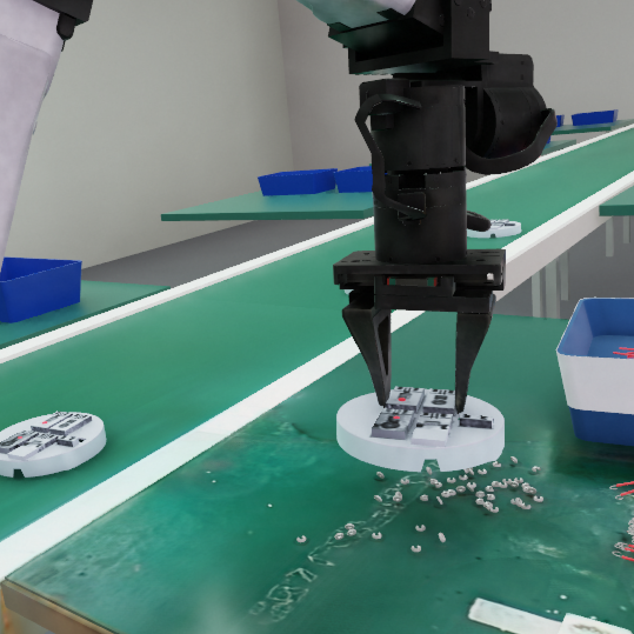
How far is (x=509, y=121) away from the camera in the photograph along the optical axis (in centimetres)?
48.3

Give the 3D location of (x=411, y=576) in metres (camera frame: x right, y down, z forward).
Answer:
(0.053, 0.150, 0.444)

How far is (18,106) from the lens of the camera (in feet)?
0.888

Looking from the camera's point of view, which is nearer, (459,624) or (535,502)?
(459,624)

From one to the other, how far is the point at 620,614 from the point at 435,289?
194mm

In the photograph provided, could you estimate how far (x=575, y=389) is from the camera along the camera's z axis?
22.91 inches

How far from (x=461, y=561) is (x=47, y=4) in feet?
1.222

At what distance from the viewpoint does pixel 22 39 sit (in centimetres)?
26.3

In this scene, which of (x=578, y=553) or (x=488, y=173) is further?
(x=488, y=173)

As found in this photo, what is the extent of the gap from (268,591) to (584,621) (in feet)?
0.547

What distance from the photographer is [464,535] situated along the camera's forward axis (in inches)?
18.98

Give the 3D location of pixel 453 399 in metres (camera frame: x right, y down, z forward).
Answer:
(0.089, 0.054, 0.508)

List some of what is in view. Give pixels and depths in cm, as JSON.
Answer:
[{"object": "white round disc", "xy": [400, 428], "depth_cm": 46.0}]

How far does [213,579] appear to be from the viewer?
451 millimetres

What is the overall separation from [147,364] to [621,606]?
0.607 meters

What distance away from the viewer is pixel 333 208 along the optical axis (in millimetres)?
2121

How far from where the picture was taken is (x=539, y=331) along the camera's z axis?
0.871 m
